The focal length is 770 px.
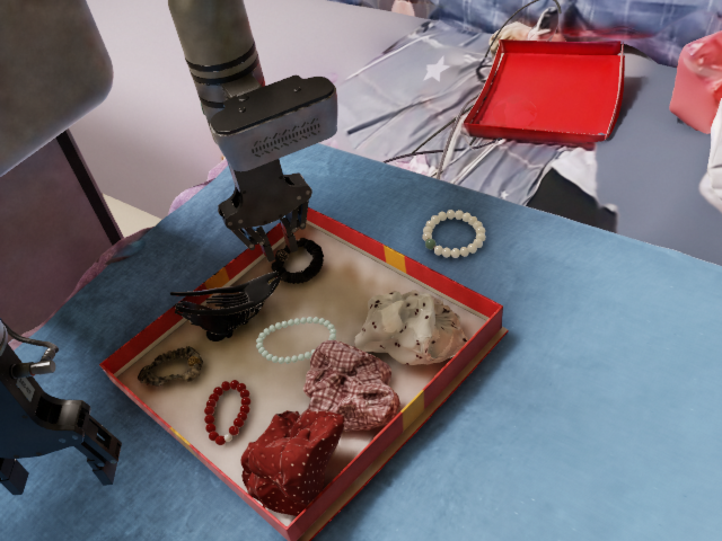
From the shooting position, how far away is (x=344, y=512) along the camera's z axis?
0.613 metres

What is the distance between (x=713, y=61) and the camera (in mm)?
1265

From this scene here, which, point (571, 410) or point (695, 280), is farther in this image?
point (695, 280)

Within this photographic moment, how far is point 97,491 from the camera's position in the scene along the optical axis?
2.160ft

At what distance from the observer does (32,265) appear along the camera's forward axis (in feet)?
3.041

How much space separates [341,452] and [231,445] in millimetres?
97

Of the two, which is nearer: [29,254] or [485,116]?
[29,254]

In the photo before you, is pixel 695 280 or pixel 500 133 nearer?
pixel 695 280

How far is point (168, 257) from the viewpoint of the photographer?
85.0cm

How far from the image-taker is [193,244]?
33.84 inches

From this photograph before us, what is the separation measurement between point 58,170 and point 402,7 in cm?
119.1

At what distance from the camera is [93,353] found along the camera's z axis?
2.517ft

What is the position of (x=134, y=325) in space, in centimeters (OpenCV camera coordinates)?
(-23.1, 5.6, 78.7)

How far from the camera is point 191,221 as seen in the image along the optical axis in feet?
2.900

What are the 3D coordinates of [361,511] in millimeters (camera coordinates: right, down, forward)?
(0, 191, 611)

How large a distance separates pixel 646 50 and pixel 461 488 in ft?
4.093

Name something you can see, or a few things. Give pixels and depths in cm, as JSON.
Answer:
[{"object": "plaid scrunchie", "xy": [358, 390], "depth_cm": 64.2}, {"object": "red polka dot scrunchie", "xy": [278, 478], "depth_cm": 58.0}, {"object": "black hair tie", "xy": [278, 265], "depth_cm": 80.5}, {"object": "white spotted scrunchie", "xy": [419, 334], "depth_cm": 65.8}, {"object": "black plastic hair clip", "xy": [247, 294], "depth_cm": 75.1}, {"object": "red box lid", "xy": [535, 70], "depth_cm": 152.7}]

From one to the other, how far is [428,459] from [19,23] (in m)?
0.487
